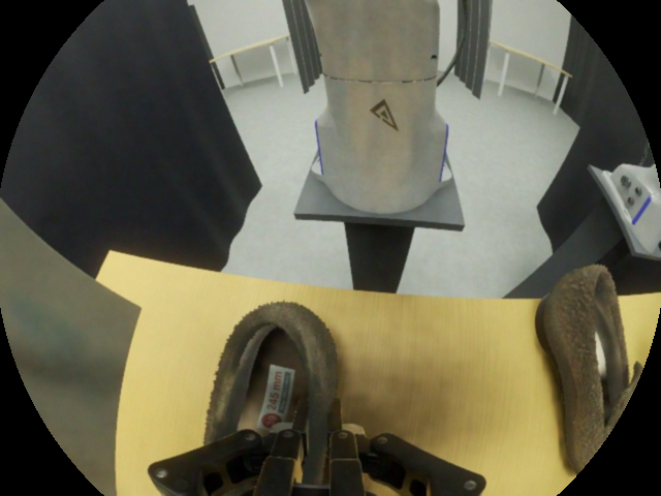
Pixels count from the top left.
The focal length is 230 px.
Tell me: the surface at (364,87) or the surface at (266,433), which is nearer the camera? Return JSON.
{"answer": "surface at (266,433)"}

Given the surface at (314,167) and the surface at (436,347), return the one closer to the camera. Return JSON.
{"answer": "surface at (436,347)"}

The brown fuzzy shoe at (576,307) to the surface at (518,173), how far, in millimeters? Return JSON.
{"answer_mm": 1780}

